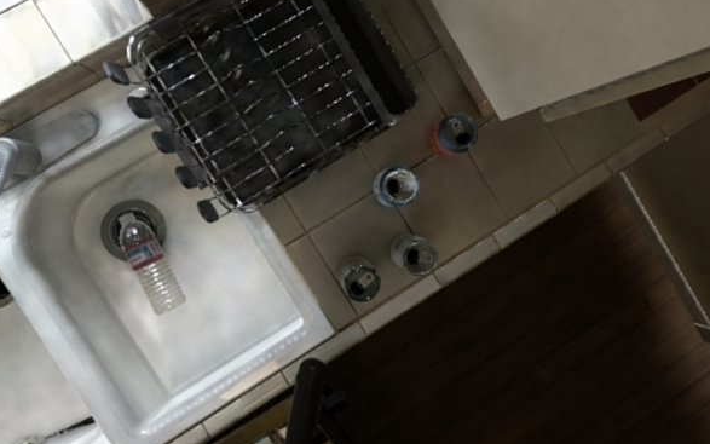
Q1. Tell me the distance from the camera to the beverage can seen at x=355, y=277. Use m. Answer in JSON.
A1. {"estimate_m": 1.04}

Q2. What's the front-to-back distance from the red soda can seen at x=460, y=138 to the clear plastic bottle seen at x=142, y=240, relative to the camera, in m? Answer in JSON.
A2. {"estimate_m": 0.24}

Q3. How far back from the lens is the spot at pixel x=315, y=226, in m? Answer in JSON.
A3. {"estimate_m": 1.19}

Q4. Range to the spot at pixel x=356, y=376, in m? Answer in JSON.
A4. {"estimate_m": 2.13}

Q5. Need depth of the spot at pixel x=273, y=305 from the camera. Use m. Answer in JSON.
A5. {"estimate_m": 1.38}

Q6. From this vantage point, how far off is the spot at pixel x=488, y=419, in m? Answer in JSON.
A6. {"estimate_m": 2.16}

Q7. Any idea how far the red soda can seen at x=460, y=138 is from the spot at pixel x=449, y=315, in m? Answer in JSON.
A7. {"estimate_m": 1.15}

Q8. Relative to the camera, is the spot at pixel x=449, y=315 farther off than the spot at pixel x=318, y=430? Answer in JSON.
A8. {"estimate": true}

